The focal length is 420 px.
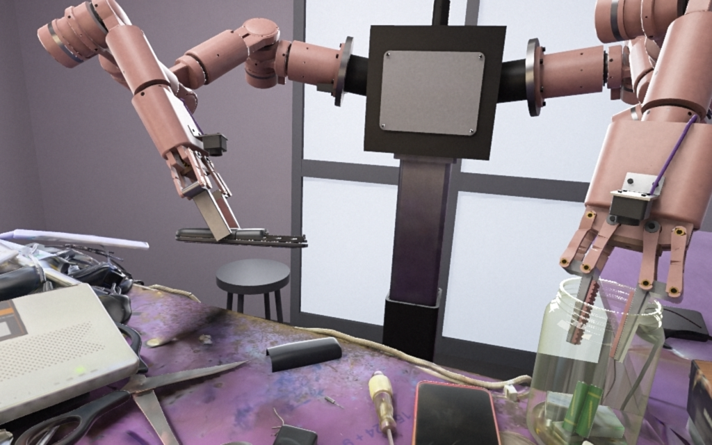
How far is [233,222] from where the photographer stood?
56.0cm

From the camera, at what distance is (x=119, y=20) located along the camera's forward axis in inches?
21.78

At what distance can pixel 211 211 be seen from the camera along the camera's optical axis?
0.516m

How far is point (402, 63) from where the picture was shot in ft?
3.082

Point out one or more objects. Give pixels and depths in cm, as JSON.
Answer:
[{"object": "white router", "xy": [45, 332], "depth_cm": 41.8}, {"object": "black elongated case", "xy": [288, 353], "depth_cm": 49.2}, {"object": "scissors", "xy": [147, 395], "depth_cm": 42.0}]

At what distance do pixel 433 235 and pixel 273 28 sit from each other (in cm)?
61.8

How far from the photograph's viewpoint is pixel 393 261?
109.0 centimetres

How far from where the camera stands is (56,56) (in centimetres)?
55.3

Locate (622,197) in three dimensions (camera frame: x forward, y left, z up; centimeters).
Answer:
(33.2, -20.9, 2.0)

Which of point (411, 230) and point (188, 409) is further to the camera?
point (411, 230)

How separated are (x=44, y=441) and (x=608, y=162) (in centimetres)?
53.9

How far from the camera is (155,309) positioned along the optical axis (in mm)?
611

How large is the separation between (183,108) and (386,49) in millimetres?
536

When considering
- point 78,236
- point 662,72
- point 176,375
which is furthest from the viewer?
point 78,236

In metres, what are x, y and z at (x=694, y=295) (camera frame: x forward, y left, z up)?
(0.694, -0.555, -0.119)

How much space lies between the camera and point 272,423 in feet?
1.325

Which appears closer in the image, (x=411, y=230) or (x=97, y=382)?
(x=97, y=382)

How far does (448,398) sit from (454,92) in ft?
2.246
